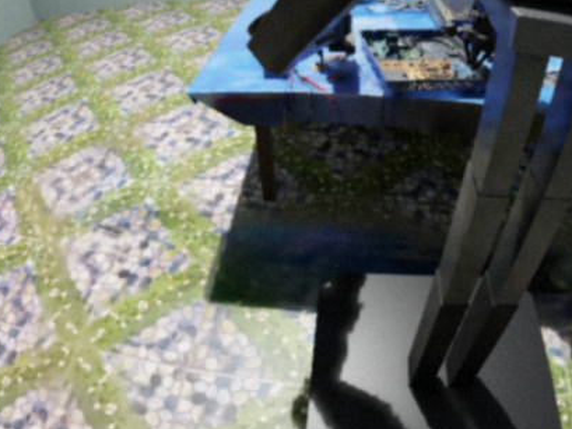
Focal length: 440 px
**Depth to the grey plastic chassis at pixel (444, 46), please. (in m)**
1.22 m.

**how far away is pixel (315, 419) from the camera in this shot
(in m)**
0.91 m.

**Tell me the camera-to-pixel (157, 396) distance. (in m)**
1.20 m.

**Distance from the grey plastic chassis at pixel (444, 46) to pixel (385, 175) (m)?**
0.71 m.

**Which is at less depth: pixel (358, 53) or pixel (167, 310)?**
Pixel (358, 53).

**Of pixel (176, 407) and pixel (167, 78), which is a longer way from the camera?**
Pixel (167, 78).

